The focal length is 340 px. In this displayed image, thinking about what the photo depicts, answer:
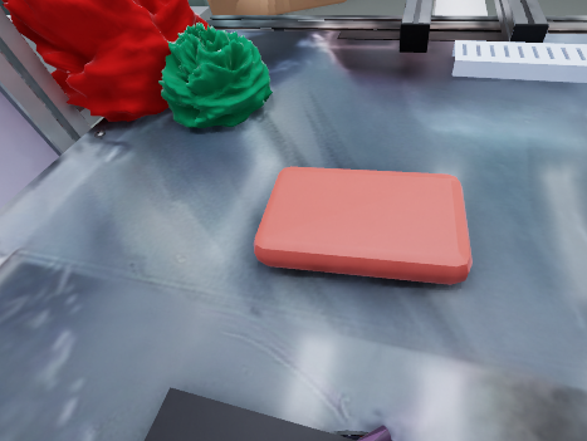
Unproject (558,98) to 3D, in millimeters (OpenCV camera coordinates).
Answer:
(228, -104, 256)

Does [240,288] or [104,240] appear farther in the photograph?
[104,240]

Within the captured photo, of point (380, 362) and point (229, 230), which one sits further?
point (229, 230)

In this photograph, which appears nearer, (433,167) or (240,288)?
(240,288)

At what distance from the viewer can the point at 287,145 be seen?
277mm

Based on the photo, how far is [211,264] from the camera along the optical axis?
21.8 cm

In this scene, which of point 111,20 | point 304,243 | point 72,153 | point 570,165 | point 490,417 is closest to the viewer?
point 490,417

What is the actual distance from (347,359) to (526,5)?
15.64 inches

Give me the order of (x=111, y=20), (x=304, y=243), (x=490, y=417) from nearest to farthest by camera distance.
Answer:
(x=490, y=417) < (x=304, y=243) < (x=111, y=20)

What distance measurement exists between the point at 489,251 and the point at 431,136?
109 millimetres

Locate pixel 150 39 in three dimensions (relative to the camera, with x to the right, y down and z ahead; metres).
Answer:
(-0.118, -0.152, 0.285)

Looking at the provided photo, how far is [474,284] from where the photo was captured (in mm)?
177

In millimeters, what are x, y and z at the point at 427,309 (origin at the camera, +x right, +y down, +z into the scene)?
(71, 46, 175)

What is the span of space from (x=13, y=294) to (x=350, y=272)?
20.5 cm

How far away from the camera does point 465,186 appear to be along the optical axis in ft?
0.71

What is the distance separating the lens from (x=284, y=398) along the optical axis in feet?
0.54

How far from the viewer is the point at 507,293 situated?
17.1 centimetres

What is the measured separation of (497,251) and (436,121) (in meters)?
0.13

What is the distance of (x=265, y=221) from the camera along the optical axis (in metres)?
0.20

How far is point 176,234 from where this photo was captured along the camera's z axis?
9.36 inches

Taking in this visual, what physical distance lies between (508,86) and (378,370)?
27.3 cm

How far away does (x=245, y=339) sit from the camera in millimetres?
185

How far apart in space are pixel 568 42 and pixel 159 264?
1.427ft
